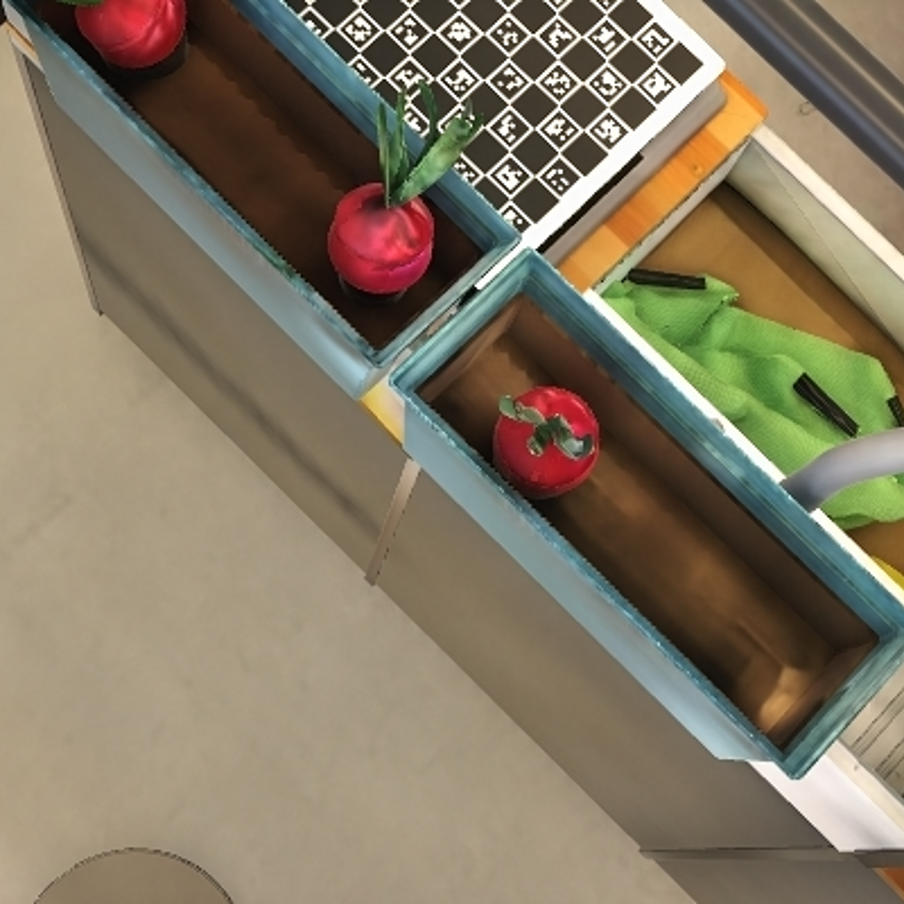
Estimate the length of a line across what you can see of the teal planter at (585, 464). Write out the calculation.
Actual size: about 26.5 cm
Endpoints: (441, 325), (851, 721)
Apparent size = sqrt((851 - 441)^2 + (721 - 325)^2) = 570 px
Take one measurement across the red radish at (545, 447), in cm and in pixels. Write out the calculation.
Actual size: about 5.1 cm
Endpoints: (545, 387), (545, 494)
Apparent size = 494 - 387 = 107 px
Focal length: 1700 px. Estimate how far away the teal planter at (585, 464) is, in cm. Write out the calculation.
Depth = focal length * actual size / apparent size = 1700 * 26.5 / 570 = 79.0 cm
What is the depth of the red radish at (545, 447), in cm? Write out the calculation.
Depth = focal length * actual size / apparent size = 1700 * 5.1 / 107 = 81.0 cm
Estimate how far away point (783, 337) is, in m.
1.080
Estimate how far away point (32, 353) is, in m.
1.516
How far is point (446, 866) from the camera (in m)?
1.459
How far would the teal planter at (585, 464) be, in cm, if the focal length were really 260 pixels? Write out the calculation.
Depth = focal length * actual size / apparent size = 260 * 26.5 / 570 = 12.1 cm
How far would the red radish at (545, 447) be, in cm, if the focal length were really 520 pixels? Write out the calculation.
Depth = focal length * actual size / apparent size = 520 * 5.1 / 107 = 24.8 cm
